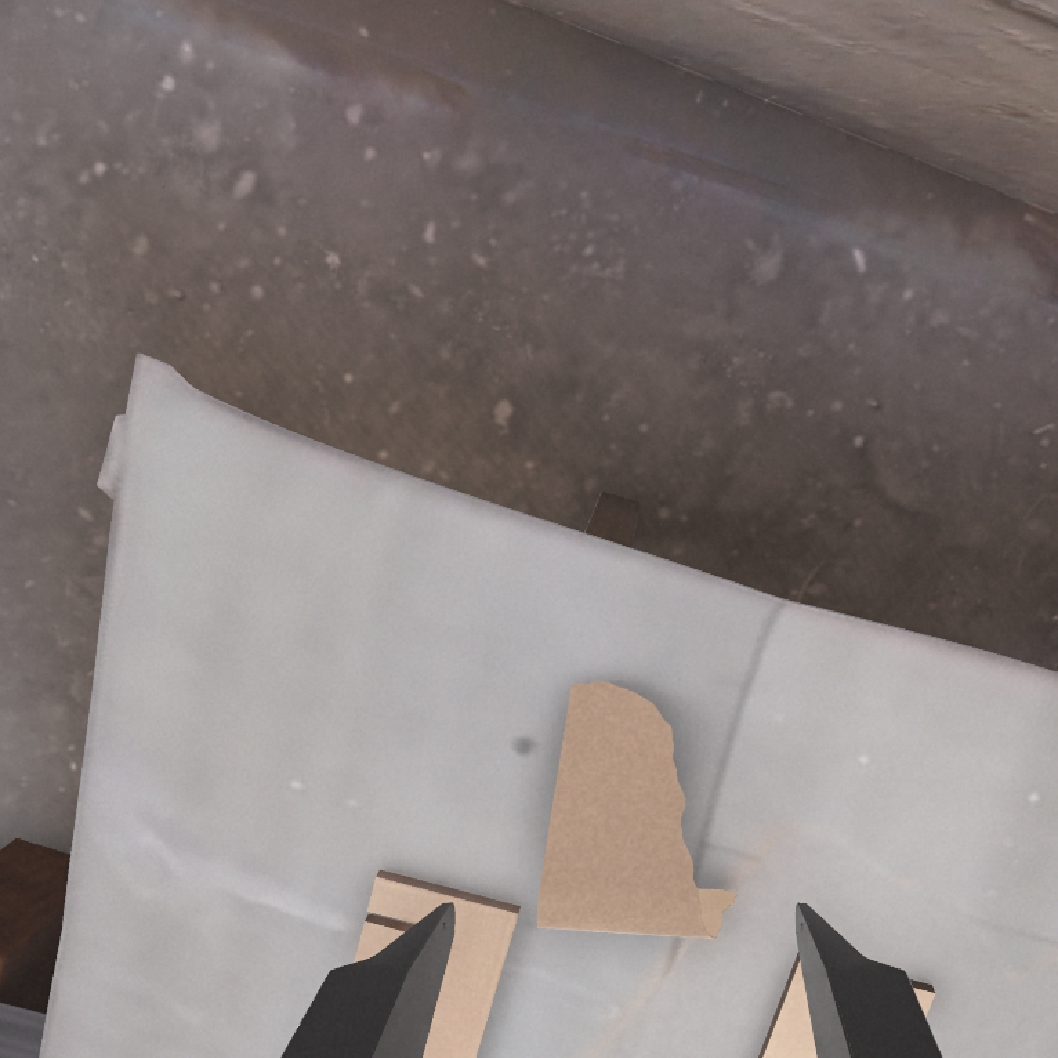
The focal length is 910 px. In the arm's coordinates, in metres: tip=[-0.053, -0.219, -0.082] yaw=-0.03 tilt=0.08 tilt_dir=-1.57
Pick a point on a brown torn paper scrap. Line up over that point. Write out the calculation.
Brown torn paper scrap: pixel (615, 739)
Spot straight below the gripper: (630, 878)
Error right in the image ≈ -0.003 m
Error up in the image ≈ 0.024 m
Image right, in the arm's axes = (cos(yaw), sin(yaw)) = (cos(-0.03), sin(-0.03)) = (1.000, -0.030)
Image up, in the arm's axes = (-sin(yaw), cos(yaw)) = (0.030, 1.000)
Move = error right · image right + error up · image up = -0.003 · (1.000, -0.030) + 0.024 · (0.030, 1.000) = (-0.002, 0.024) m
Goal = tip + move = (-0.053, -0.219) + (-0.002, 0.024) = (-0.055, -0.195) m
Length of the move = √((-0.002)² + 0.024²) = 0.024 m
Lined up already (within 0.02 m)? 0.024 ≥ 0.02, so no
